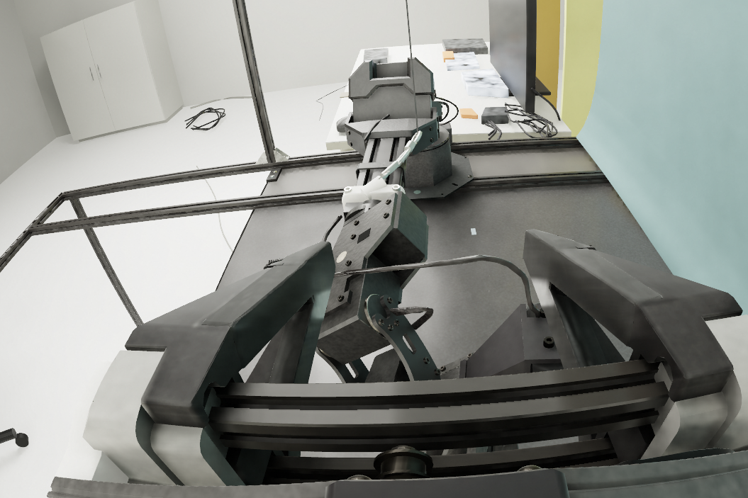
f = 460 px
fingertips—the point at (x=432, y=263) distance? 9.6 centimeters
